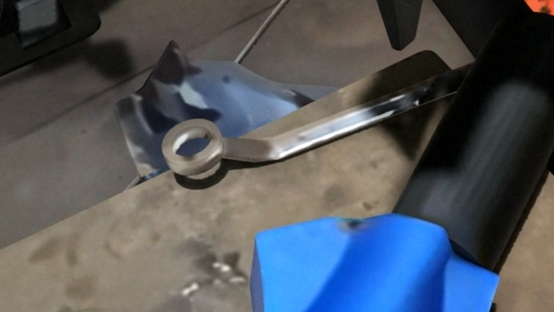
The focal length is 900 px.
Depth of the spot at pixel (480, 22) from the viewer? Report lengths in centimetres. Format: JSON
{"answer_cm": 66.8}

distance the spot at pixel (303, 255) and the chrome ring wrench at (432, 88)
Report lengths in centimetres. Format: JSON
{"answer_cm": 12.9}

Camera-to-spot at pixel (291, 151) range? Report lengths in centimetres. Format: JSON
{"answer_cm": 40.4}

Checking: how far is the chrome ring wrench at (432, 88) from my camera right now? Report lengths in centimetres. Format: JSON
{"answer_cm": 40.9}

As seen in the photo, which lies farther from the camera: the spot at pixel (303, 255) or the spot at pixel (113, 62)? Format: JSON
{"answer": "spot at pixel (113, 62)"}

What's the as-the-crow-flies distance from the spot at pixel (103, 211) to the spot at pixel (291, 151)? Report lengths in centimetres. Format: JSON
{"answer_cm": 8.9}

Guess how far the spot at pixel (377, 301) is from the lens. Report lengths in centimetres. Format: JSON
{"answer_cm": 29.1}

